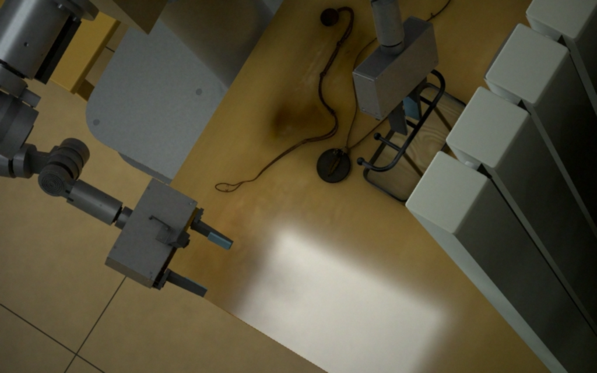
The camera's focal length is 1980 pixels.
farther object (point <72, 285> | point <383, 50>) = point <72, 285>
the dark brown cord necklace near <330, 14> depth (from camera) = 11.3 ft
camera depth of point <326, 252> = 10.9 ft
